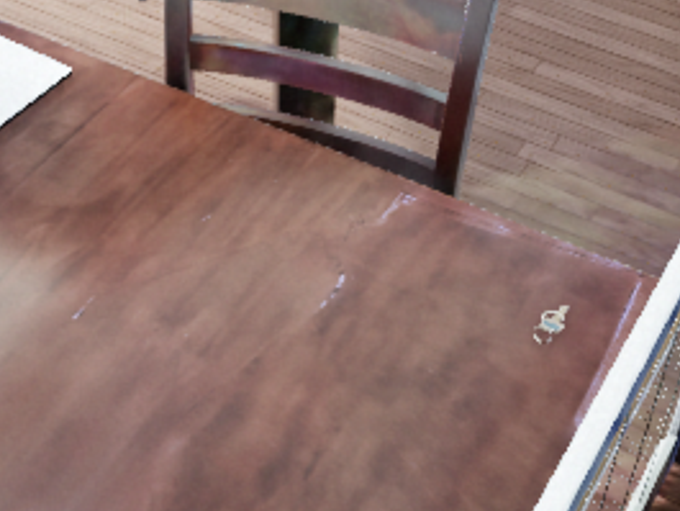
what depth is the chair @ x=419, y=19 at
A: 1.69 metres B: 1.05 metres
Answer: A
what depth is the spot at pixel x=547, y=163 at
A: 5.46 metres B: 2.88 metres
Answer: B
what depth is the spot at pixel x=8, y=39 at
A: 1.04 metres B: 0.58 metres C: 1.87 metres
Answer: C
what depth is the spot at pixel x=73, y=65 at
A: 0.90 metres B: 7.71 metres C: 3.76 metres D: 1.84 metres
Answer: D
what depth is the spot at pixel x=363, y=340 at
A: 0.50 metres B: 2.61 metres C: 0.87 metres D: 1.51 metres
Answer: D
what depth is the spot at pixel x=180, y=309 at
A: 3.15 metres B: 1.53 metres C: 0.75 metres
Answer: B
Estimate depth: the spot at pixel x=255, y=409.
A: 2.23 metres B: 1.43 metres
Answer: B
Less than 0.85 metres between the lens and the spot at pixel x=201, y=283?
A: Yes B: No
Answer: B
